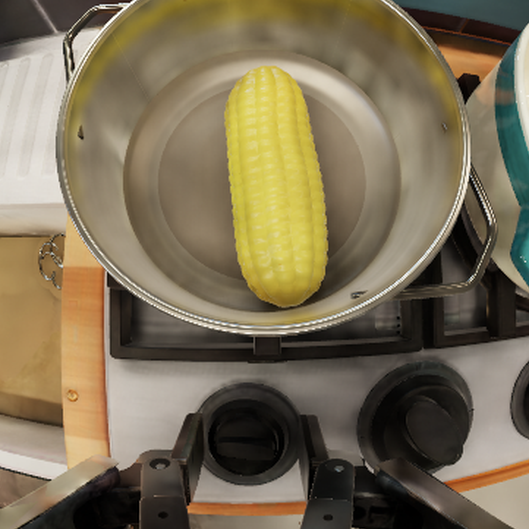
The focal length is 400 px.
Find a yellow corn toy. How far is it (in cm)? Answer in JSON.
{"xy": [267, 239], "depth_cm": 12.3}
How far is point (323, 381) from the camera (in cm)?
16.7
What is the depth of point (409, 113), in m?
0.134
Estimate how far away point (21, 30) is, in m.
0.204
